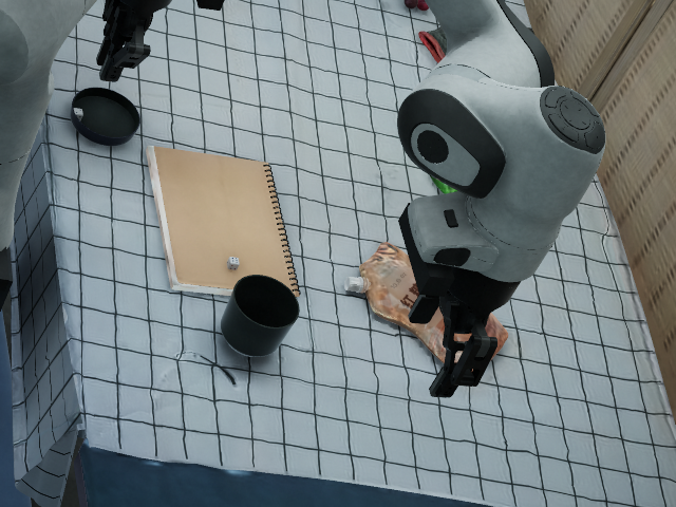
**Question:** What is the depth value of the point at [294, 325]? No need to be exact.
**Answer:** Its depth is about 2.6 m.

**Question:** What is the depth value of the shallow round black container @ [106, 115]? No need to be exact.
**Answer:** Its depth is about 2.7 m.

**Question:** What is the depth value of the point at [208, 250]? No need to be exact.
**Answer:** Its depth is about 2.6 m.

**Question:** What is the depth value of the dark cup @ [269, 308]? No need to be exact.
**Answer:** Its depth is about 2.6 m.

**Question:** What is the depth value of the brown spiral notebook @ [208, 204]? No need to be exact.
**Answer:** Its depth is about 2.7 m.

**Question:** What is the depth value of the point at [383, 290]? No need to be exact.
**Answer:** Its depth is about 2.7 m.

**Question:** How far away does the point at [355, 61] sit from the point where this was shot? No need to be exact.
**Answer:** The depth is 3.0 m.

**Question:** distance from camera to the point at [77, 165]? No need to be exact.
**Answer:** Roughly 2.7 m.

